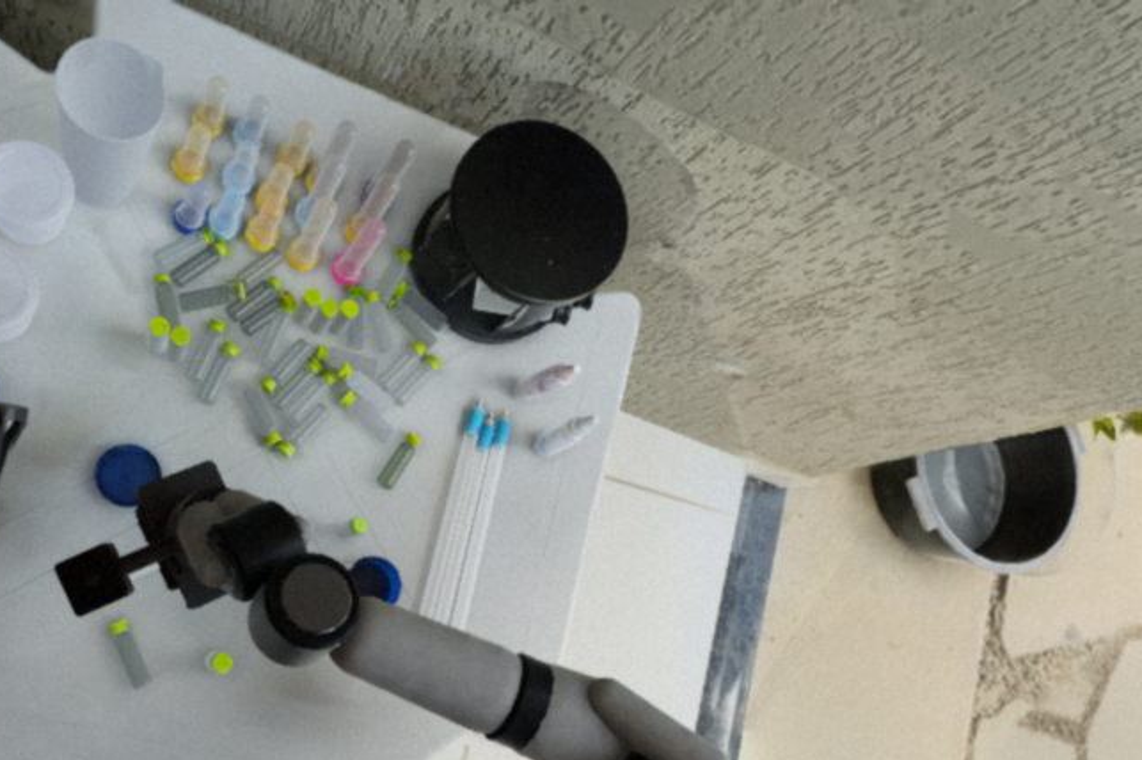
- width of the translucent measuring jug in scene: 8.7 centimetres.
